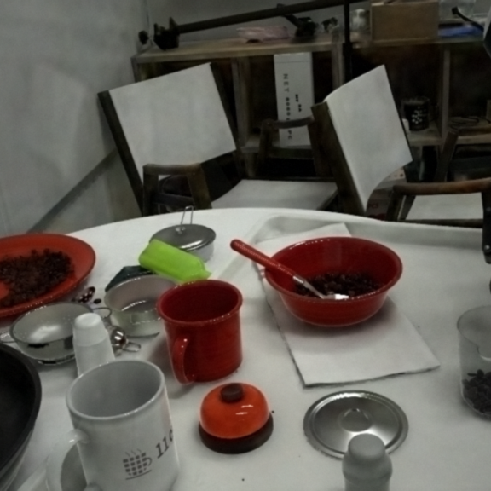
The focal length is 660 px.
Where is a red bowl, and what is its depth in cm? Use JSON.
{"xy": [352, 253], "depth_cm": 85.7}
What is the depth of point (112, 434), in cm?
51.9
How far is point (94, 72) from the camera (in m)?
1.962
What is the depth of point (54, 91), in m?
1.704
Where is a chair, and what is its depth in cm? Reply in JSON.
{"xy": [155, 147], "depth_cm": 208.9}
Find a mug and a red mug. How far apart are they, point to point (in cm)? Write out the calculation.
Mug: at (135, 429), depth: about 52.4 cm
Red mug: at (199, 310), depth: about 75.4 cm
Offset in the image plane: about 7.7 cm
Depth offset = 75.4 - 52.4 = 23.0 cm
Total distance = sqrt(offset in the image plane^2 + depth offset^2) = sqrt(7.7^2 + 23.0^2) = 24.3 cm
